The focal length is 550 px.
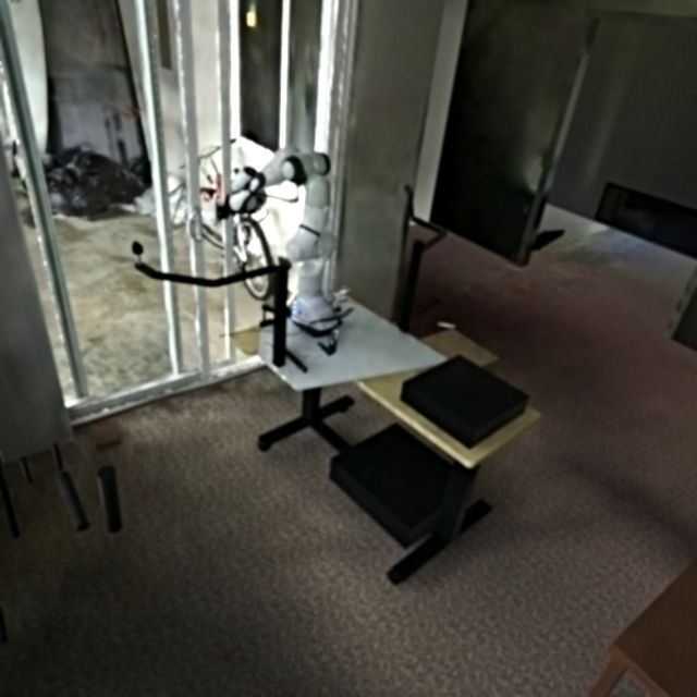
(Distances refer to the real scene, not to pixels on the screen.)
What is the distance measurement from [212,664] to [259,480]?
34.25 inches

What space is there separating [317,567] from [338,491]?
16.95 inches

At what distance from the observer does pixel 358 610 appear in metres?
2.135

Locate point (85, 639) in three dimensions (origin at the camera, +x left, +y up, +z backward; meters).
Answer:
(0.936, -1.036, -1.946)

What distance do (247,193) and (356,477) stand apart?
1323mm

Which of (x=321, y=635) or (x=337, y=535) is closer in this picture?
(x=321, y=635)

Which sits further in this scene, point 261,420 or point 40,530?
point 261,420

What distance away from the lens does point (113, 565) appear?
7.212ft

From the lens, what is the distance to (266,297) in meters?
4.158

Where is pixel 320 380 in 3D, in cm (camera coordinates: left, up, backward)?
(11.1, -12.9, -218.9)

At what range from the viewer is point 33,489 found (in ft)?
8.132

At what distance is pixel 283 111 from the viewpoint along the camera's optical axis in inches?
154.32

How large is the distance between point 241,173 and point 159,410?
137.5 centimetres

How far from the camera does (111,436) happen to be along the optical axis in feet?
9.054

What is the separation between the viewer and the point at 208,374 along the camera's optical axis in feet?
10.475

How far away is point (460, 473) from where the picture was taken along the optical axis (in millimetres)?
2126

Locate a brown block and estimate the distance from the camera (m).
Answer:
(107, 435), 2.763 m

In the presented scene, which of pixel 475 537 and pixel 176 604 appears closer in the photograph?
pixel 176 604
